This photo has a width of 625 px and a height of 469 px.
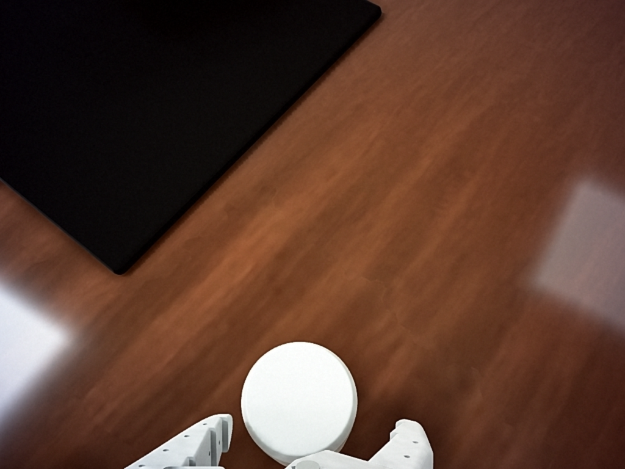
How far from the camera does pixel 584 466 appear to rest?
0.723 feet

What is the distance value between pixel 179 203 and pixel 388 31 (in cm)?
18.1

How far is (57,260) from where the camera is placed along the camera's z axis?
26.7cm

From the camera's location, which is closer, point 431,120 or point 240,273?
point 240,273

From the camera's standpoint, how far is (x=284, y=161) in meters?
0.29

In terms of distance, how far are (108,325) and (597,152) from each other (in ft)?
0.92

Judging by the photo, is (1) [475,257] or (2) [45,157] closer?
(1) [475,257]

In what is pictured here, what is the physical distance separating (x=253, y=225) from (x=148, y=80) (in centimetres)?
11.9

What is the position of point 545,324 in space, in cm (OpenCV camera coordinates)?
(11.3, 4.4, 24.9)

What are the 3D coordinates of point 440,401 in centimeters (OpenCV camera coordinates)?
(5.8, 7.6, 23.3)

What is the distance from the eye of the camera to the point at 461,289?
0.844 feet

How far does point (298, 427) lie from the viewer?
0.17m

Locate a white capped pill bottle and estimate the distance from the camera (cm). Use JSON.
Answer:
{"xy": [312, 383], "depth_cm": 18.0}

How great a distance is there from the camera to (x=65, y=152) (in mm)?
291

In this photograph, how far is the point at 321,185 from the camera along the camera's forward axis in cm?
28.6

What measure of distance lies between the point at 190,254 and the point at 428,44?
204mm

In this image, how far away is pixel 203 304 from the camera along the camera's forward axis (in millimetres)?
255

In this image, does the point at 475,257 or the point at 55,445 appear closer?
the point at 55,445
